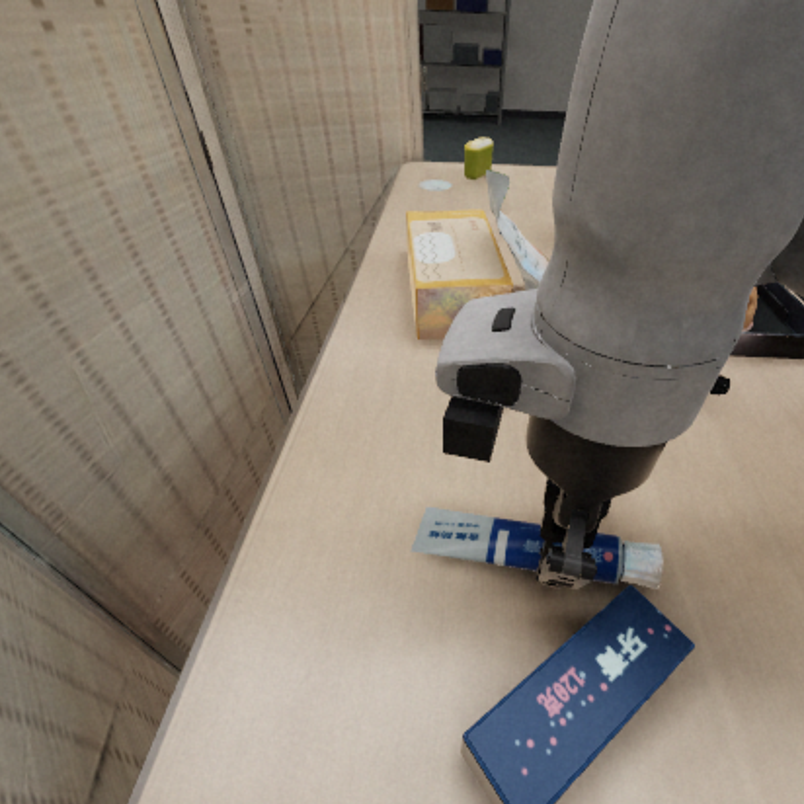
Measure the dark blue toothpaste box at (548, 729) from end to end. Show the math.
Physical size ≈ 14.4 cm
Opposite edges: (485, 793), (664, 614)
Apparent size = √((664 - 485)² + (793 - 614)²) = 253 px
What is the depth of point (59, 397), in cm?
49.3
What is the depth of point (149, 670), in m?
0.620
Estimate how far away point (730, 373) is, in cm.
54.2
